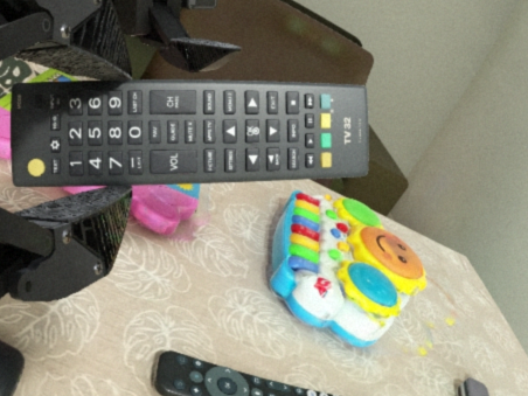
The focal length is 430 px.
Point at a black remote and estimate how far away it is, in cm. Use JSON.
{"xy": [81, 144], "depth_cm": 17.9}
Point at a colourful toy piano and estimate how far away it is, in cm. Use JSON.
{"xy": [355, 257], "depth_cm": 46.3}
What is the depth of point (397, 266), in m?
0.455
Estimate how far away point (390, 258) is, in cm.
46.2
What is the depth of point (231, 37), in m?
0.875
